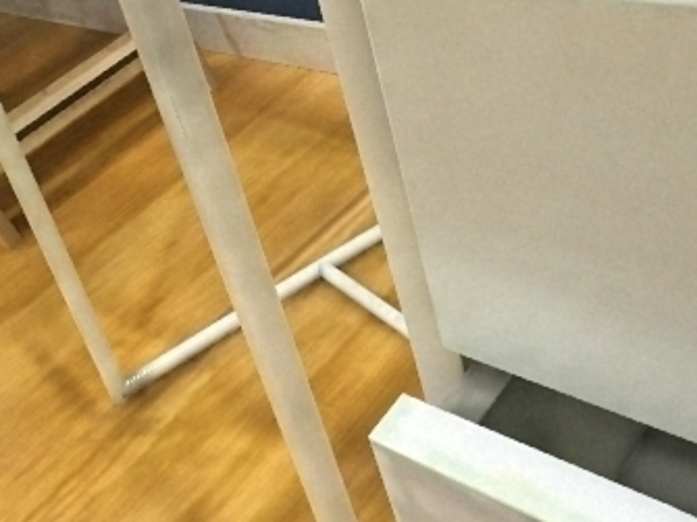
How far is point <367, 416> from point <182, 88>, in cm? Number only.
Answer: 56
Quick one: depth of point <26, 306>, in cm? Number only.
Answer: 110
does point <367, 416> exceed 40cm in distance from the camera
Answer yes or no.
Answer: Yes
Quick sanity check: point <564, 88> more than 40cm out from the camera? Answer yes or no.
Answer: No
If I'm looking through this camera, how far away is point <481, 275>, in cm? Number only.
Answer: 20
